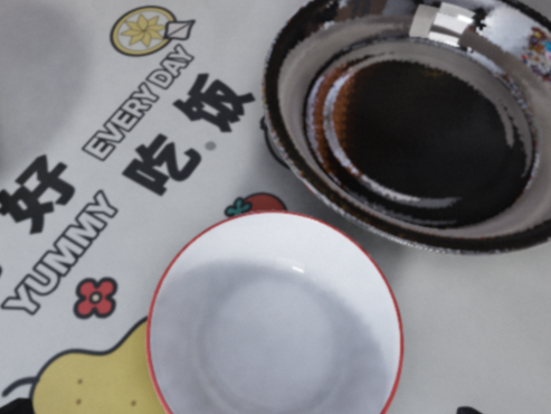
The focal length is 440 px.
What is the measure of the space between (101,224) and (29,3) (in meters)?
0.156

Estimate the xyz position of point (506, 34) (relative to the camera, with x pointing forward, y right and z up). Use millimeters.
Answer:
(237, 120, 90)

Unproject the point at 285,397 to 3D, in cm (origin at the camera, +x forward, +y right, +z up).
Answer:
(16.5, 0.3, -7.1)

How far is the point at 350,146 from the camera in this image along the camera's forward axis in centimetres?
22.0

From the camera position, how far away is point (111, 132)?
8.59 inches

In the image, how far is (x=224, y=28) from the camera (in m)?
0.254

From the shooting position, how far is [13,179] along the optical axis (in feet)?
0.668

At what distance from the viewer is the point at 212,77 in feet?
0.779

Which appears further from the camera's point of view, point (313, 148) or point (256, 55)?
point (256, 55)

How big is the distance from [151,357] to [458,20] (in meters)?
0.229

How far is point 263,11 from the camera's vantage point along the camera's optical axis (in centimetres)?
26.2

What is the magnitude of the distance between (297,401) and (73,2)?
250mm

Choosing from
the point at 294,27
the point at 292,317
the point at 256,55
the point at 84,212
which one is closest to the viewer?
the point at 292,317

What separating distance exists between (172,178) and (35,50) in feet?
0.380

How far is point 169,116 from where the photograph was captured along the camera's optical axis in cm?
22.4

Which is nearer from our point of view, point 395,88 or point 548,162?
point 548,162

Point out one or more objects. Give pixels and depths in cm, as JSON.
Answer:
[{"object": "white bowl", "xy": [286, 312], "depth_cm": 17.9}]

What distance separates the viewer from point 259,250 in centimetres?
18.1
